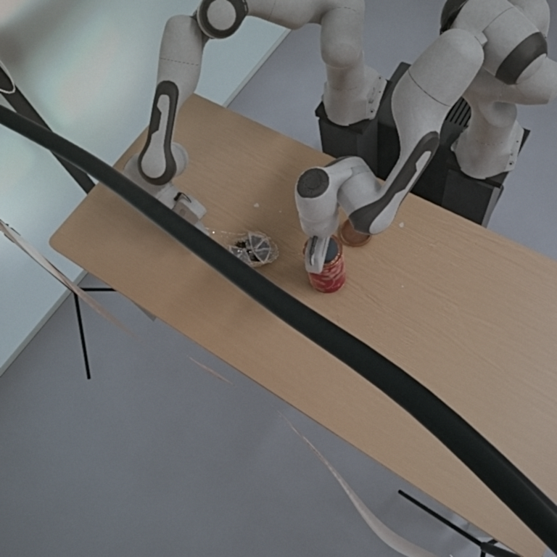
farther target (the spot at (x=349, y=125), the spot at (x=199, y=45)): The spot at (x=349, y=125)
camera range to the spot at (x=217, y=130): 1.92 m
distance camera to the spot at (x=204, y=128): 1.93 m
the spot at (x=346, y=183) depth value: 1.24 m
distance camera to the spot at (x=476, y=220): 1.88 m
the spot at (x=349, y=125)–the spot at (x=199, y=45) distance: 0.55 m
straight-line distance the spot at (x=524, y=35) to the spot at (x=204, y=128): 1.12 m
